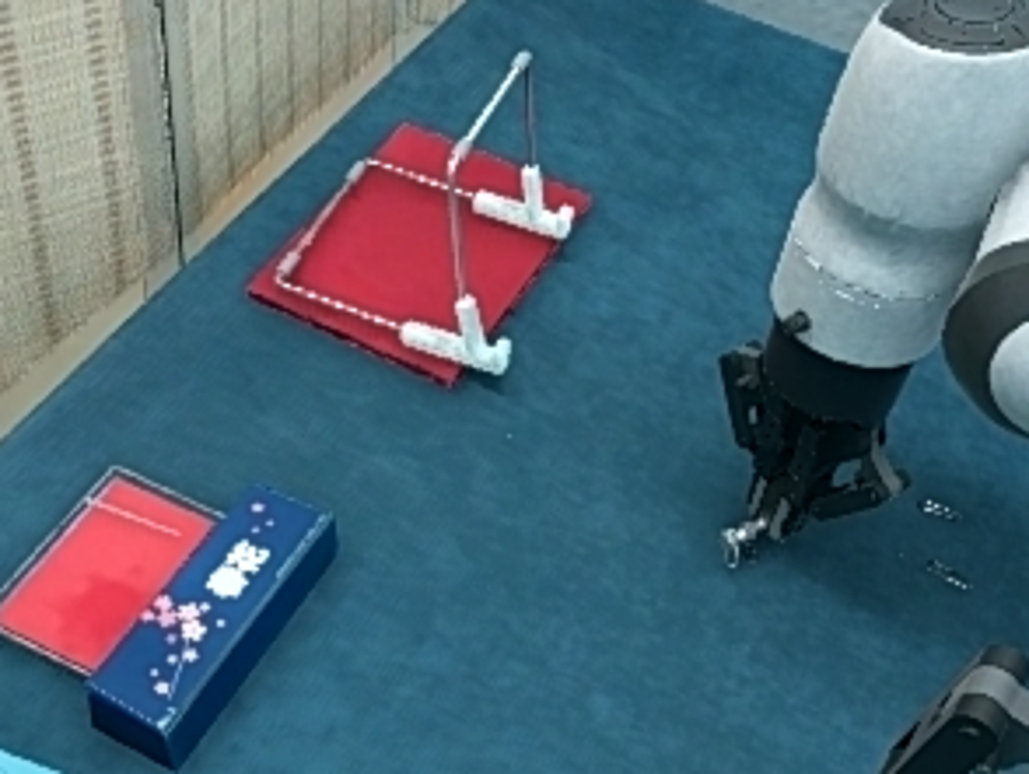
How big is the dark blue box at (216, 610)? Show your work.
True span ~ 16.5 cm
Endpoints: (119, 742), (298, 500)
Span in pixels = sqrt((298 - 119)**2 + (742 - 500)**2) = 301 px
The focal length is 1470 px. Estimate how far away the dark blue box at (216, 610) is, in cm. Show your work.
Depth = focal length * true span / span in pixels = 1470 * 16.5 / 301 = 80.6 cm
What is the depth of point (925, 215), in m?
0.653
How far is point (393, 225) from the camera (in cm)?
104.4
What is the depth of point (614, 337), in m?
1.003
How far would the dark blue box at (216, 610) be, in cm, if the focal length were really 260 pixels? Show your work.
Depth = focal length * true span / span in pixels = 260 * 16.5 / 301 = 14.3 cm
